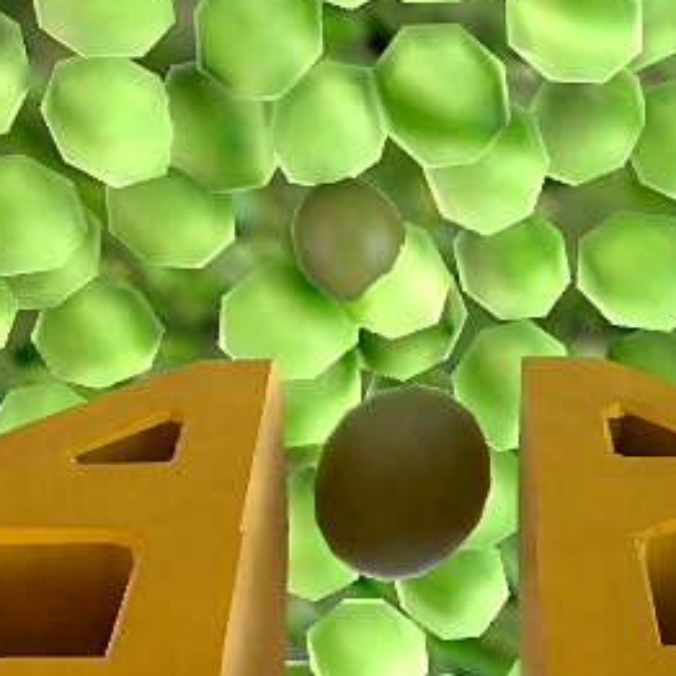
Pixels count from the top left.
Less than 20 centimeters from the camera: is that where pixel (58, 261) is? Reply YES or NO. YES
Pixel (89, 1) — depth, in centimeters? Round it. About 13 centimeters
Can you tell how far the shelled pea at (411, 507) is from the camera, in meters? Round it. About 0.09 meters
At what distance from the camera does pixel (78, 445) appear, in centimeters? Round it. About 8 centimeters
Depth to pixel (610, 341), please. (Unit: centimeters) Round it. About 16 centimeters
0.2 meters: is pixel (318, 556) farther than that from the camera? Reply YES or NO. NO
